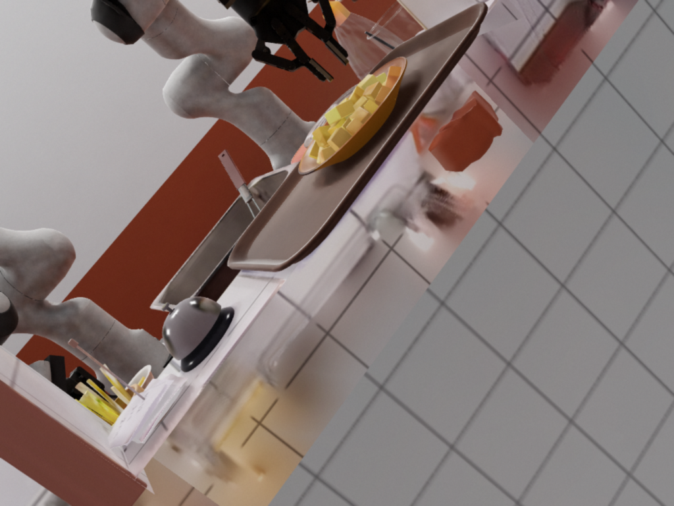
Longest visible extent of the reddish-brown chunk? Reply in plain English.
Roughly 11.8 centimetres.
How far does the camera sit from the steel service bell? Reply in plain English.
91.4 centimetres.
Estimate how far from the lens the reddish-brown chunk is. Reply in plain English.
Depth: 115.9 centimetres.
